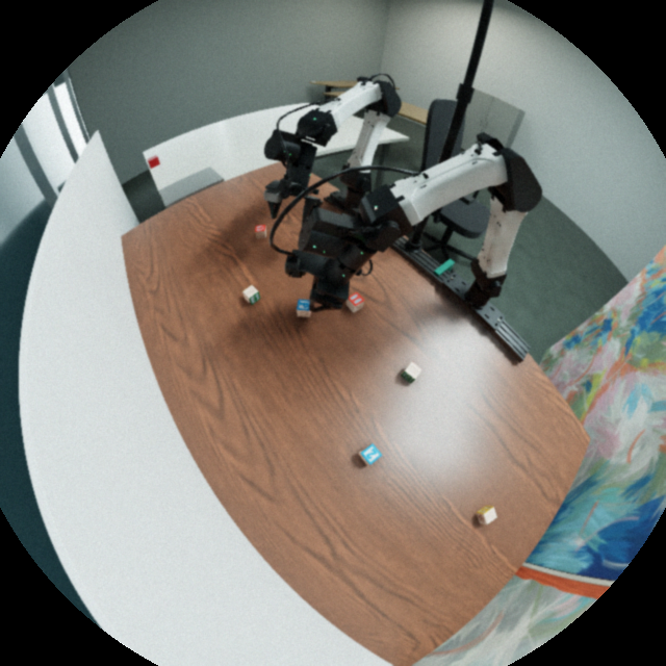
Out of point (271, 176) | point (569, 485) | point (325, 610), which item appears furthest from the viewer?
point (271, 176)

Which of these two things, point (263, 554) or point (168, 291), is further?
point (168, 291)

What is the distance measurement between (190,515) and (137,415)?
0.600 feet

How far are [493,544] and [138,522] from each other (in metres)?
0.66

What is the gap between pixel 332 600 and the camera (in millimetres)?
313

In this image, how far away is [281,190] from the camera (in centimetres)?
49.0

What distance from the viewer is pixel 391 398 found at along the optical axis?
0.53 metres

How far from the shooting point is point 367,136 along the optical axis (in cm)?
58.1

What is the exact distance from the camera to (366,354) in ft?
1.90

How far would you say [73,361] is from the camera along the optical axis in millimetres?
217

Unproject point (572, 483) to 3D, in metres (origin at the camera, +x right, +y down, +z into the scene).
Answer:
(0.678, 0.425, 0.415)

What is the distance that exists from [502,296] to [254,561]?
2097 mm

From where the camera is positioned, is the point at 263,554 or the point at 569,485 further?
the point at 569,485

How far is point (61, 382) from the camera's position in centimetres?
17.6

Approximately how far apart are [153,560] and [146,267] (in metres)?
0.81

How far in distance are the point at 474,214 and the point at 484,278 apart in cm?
119.7

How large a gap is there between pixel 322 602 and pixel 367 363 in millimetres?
536

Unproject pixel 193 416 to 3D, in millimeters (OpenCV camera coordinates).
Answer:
(-301, 180, 481)

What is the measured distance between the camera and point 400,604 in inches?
12.09

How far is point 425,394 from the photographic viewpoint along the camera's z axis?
1.766 ft

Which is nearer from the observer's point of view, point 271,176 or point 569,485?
point 569,485

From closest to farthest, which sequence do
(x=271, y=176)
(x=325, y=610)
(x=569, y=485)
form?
(x=325, y=610)
(x=569, y=485)
(x=271, y=176)

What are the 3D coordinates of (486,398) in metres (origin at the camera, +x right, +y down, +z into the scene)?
(0.372, 0.157, 0.538)
